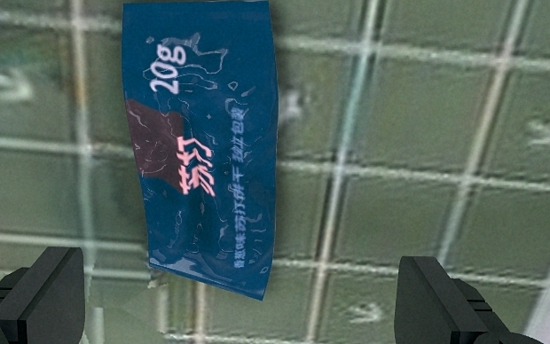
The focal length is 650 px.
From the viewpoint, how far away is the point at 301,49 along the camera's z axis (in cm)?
22.9

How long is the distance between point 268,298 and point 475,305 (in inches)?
6.70

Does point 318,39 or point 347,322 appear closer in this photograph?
point 318,39

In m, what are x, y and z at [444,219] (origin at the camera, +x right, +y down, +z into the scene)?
(0.070, 0.019, 0.271)

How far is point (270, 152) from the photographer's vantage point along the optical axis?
0.782ft

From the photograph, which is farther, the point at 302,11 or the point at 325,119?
the point at 325,119

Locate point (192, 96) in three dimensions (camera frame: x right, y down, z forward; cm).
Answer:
(-2.8, -2.6, 22.2)

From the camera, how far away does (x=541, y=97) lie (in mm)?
242

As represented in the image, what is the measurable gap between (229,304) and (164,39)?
0.13 metres

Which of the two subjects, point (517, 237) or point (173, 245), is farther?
point (517, 237)

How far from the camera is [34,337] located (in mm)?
113

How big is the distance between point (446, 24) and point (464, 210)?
0.08m

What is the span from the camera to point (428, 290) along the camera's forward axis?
0.13 meters

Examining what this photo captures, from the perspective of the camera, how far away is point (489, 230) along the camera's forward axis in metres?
0.28

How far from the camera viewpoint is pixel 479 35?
0.23 metres

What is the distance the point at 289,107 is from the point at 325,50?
2.6 centimetres

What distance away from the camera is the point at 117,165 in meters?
0.25

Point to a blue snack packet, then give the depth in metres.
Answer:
(229, 63), 0.217 metres
